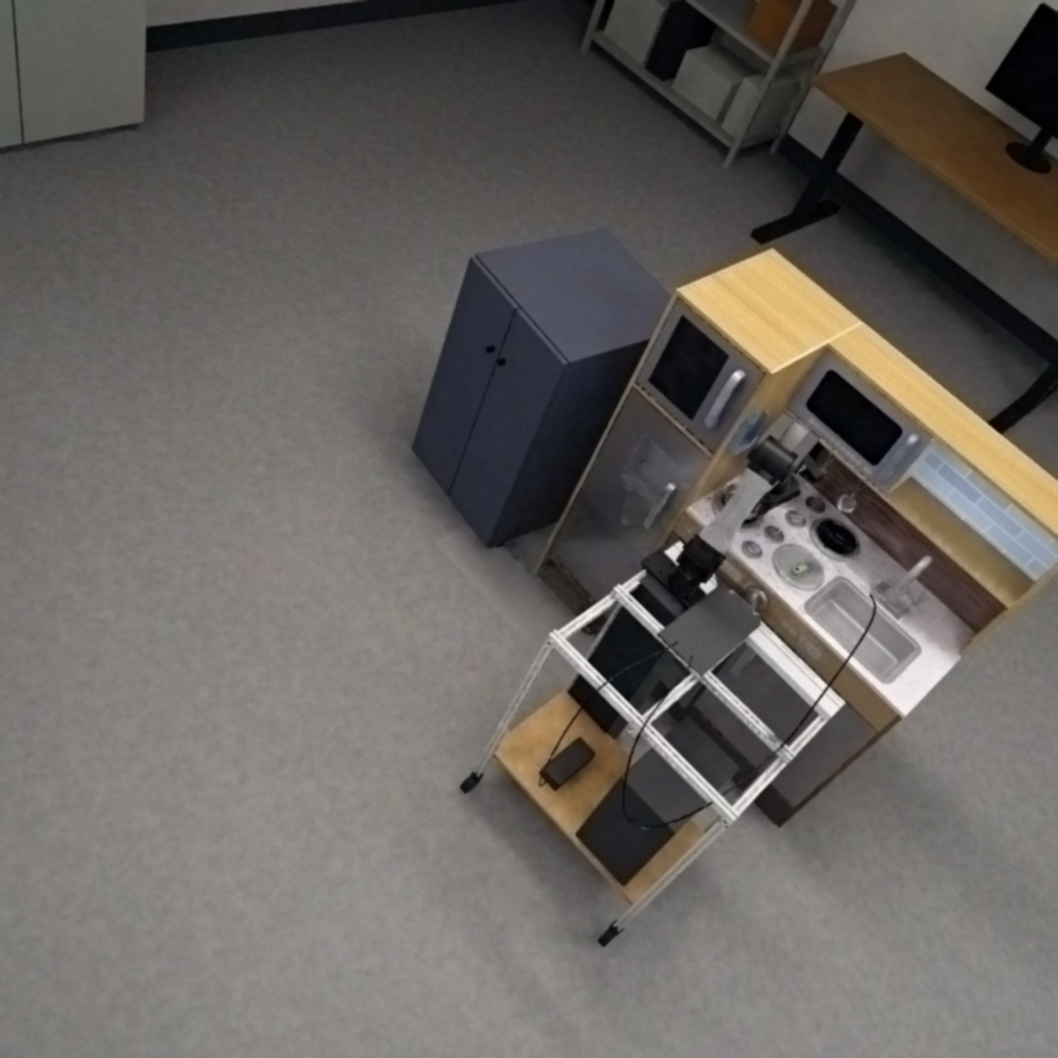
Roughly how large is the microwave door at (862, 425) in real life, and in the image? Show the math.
Actual size ~ 31.0 cm
Opposite edges: (806, 378), (910, 466)
Size in pixels = sqrt((910 - 806)**2 + (466 - 378)**2) = 136 px
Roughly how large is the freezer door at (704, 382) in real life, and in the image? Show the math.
Actual size ~ 26.1 cm
Opposite edges: (656, 340), (740, 413)
Size in pixels = sqrt((740 - 656)**2 + (413 - 340)**2) = 111 px
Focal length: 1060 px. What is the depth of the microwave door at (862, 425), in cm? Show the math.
Distance from the camera = focal length * actual size / size in pixels = 1060 * 31.0 / 136 = 241.6 cm
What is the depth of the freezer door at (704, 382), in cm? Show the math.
Distance from the camera = focal length * actual size / size in pixels = 1060 * 26.1 / 111 = 249.2 cm
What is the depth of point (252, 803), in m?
2.441
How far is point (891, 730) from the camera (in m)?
3.139
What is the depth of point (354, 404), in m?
3.334
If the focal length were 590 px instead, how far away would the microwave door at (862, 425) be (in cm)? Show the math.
Distance from the camera = focal length * actual size / size in pixels = 590 * 31.0 / 136 = 134.5 cm
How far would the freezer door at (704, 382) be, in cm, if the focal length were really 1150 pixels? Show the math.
Distance from the camera = focal length * actual size / size in pixels = 1150 * 26.1 / 111 = 270.4 cm
